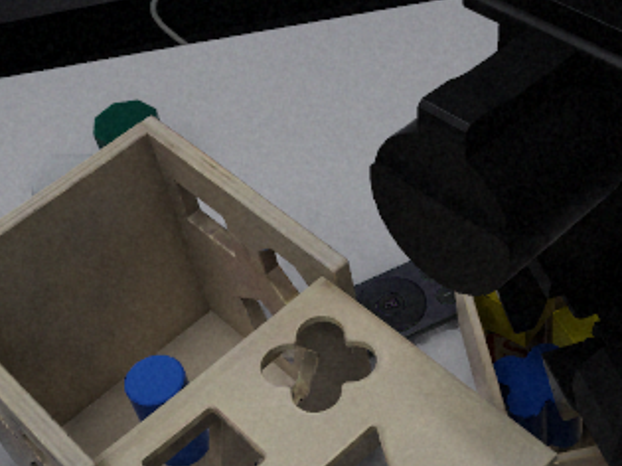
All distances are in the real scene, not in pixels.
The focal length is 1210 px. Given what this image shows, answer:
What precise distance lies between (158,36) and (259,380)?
1698mm

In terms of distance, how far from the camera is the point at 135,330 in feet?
2.094

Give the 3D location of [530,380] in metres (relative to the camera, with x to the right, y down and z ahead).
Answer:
(0.103, 0.069, 0.563)

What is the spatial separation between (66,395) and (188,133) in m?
0.218

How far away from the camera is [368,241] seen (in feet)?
2.284

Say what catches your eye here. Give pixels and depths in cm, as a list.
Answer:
- shape sorter wooden cube (87, 267): 59.1 cm

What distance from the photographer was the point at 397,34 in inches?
32.07

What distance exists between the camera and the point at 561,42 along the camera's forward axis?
367mm

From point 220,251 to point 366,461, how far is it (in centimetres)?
12.6

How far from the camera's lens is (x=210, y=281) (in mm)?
641

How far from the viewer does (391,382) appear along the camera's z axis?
0.471m

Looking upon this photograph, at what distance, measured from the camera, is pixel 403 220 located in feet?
1.257

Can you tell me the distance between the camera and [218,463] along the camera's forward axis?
1.686 ft

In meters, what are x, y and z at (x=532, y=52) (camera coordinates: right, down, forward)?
(0.067, -0.055, 0.364)
